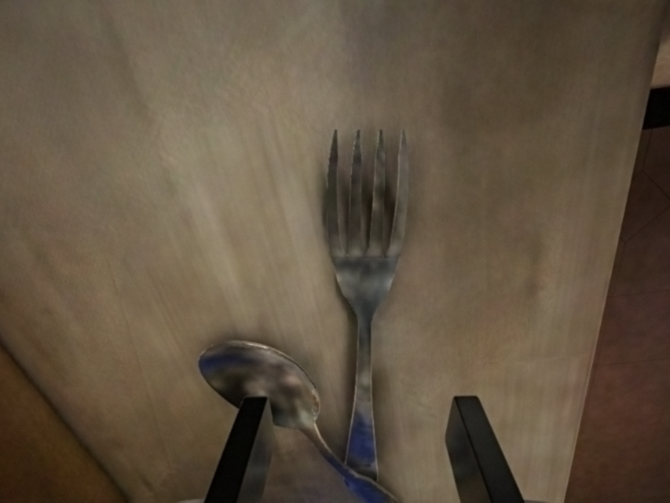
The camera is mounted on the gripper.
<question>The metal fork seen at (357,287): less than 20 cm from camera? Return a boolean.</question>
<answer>True</answer>
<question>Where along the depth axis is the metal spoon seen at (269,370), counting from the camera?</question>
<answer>About 14.8 cm.</answer>
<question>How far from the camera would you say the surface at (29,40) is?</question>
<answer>About 9.9 cm.</answer>
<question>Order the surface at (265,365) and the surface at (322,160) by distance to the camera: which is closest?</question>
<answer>The surface at (322,160).</answer>
